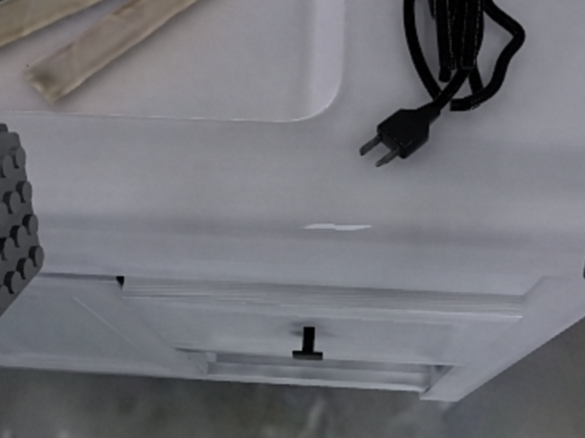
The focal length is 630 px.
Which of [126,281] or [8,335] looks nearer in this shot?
[126,281]

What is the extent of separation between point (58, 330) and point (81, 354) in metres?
0.132

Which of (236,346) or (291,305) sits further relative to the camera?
(236,346)

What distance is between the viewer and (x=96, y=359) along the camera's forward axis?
0.818 m

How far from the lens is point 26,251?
94 mm

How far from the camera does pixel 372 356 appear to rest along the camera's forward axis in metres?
0.617

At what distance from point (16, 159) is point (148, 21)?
47.7 cm

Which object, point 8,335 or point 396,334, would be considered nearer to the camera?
point 396,334

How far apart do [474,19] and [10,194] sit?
0.290 metres

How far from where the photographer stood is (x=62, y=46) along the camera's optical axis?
0.526 metres

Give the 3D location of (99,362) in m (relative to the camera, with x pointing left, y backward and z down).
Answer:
(0.250, -0.823, 0.186)

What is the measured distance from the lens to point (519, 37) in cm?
33.7

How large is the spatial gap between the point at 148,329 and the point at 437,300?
294mm

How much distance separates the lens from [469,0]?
327mm

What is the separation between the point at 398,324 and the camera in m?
0.518

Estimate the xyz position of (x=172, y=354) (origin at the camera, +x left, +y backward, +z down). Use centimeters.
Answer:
(13.8, -73.1, 15.7)

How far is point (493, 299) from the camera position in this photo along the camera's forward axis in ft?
1.521

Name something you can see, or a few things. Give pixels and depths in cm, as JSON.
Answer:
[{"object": "white vanity drawer", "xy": [210, 324], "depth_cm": 55.8}, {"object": "black cord", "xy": [442, 24], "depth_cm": 31.6}]
